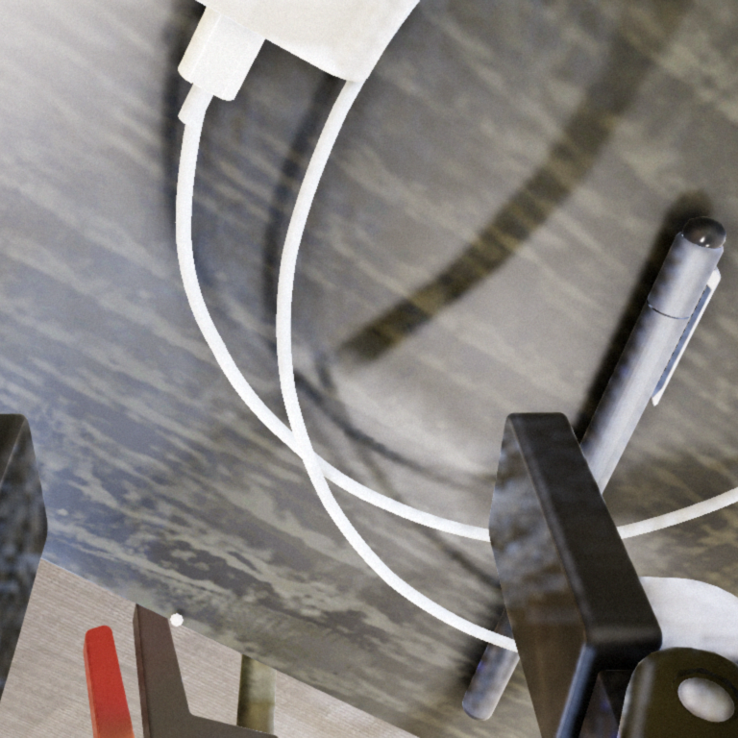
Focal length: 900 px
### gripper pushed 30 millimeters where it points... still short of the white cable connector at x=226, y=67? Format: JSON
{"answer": true}

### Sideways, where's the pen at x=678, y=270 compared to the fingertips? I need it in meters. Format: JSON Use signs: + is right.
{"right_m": 0.077}

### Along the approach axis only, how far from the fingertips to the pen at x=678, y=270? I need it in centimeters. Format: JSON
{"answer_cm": 5.5}

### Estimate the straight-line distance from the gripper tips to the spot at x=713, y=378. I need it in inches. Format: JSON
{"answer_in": 4.7}

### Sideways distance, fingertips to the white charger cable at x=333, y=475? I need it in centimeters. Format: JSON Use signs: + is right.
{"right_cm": 1.4}

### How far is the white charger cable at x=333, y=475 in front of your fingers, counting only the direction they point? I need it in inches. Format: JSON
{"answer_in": 2.0}

